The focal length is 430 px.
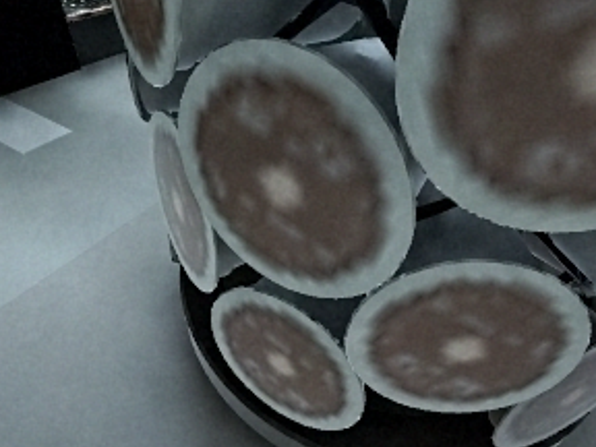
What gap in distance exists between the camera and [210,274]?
0.375ft

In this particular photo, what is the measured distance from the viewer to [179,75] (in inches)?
4.68

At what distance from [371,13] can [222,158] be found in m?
0.037

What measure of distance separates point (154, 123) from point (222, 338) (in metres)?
0.065

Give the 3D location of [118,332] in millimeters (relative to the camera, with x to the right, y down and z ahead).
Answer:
(-73, 46, 193)

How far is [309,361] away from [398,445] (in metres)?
0.052

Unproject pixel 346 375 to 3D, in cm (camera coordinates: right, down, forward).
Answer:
(1.3, 3.8, 10.8)

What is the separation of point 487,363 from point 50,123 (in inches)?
12.48

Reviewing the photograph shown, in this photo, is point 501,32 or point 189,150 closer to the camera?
point 501,32

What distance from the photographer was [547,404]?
0.111 m

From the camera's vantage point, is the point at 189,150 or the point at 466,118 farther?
the point at 189,150

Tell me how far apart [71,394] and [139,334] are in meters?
0.031

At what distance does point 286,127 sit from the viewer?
0.237 feet

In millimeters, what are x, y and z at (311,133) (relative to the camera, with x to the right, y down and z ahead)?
(3, -15, 70)

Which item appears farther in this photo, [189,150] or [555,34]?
[189,150]

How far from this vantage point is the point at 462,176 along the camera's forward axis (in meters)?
0.060

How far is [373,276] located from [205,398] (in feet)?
0.391

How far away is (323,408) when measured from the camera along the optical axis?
12.2 cm

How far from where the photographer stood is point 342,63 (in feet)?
0.240

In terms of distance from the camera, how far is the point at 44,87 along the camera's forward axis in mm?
349

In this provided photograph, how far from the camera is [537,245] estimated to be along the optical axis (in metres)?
0.127
